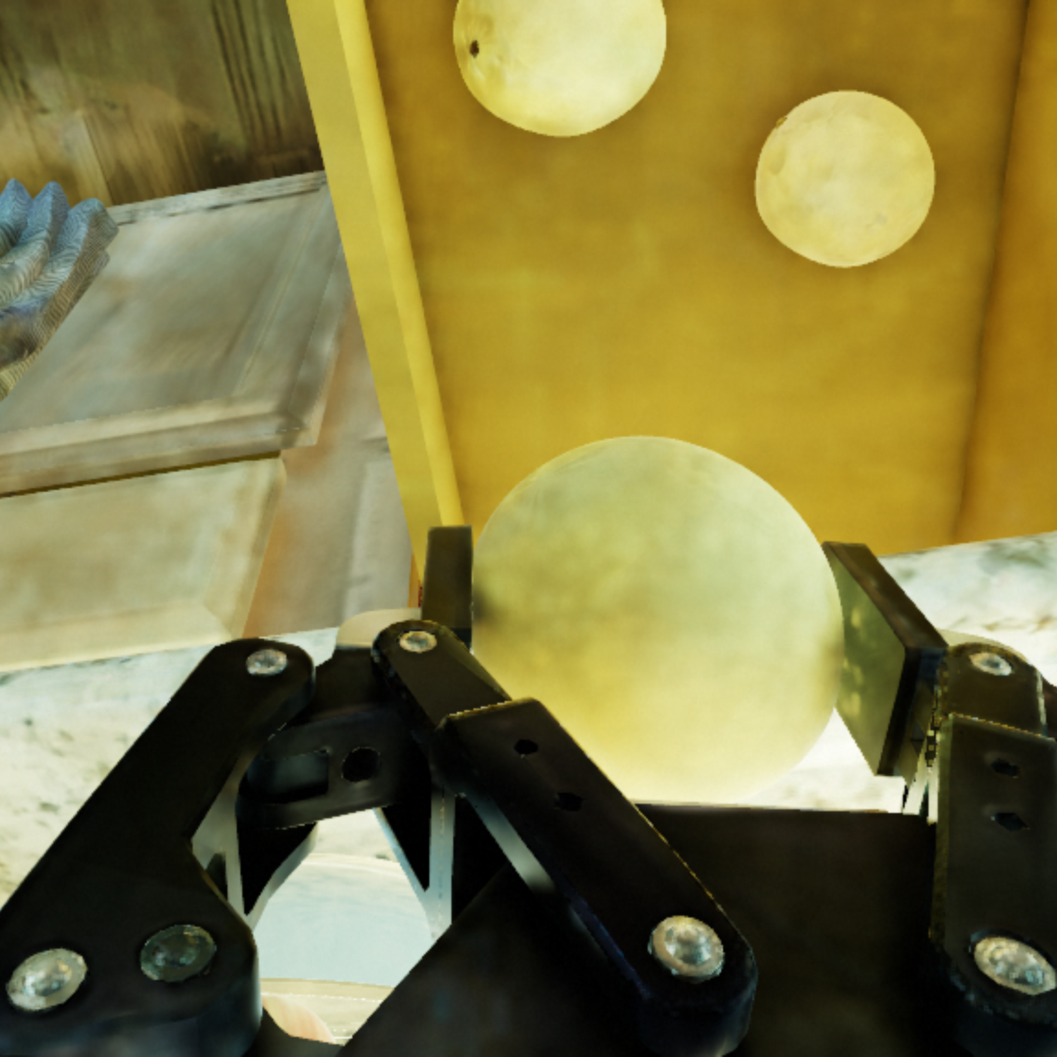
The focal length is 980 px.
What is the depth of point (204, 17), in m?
1.01
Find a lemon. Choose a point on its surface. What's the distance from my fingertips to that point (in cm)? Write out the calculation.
Where the fingertips would meet: at (632, 574), depth ≈ 17.5 cm
Lemon: at (872, 186), depth ≈ 33.0 cm
Forward = object depth − fingertip depth = 33.0 − 17.5 = 15.5 cm
Right of the fingertips ≈ 10.7 cm
Down from the fingertips ≈ -12.3 cm
Total distance = √(forward² + right² + down²) = √(15.5² + 10.7² + (-12.3)²) = 22.5 cm
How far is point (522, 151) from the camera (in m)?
0.38
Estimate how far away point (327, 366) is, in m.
0.57
